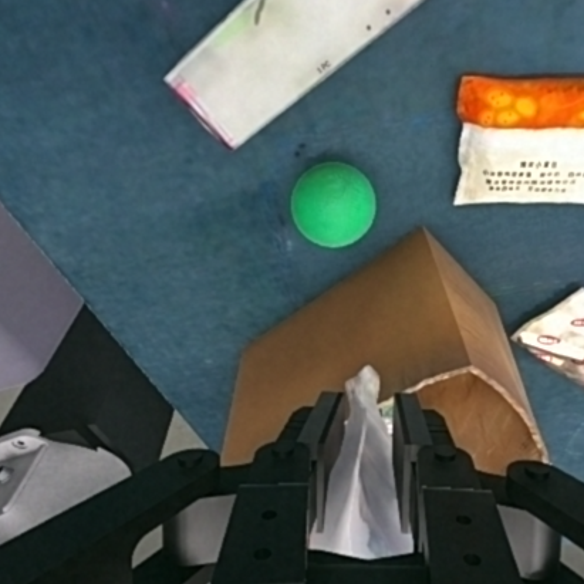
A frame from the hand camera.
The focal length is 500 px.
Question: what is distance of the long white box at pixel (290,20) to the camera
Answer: Its depth is about 280 mm.

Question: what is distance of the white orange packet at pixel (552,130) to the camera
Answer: Its depth is about 323 mm.

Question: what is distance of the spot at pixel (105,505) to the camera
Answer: Its depth is about 97 mm.

